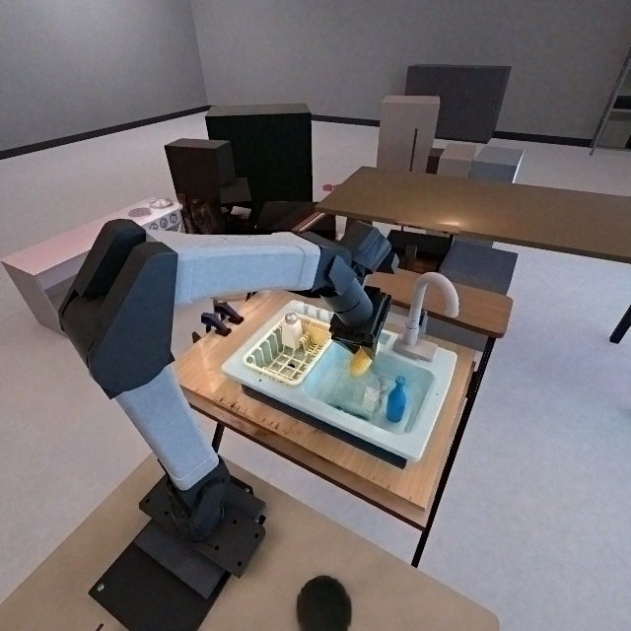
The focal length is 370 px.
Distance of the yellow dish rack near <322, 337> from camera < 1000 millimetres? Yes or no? Yes.
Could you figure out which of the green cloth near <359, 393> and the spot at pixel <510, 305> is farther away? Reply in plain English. I think the spot at pixel <510, 305>.
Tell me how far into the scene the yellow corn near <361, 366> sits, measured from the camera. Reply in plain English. It's about 635 millimetres away.
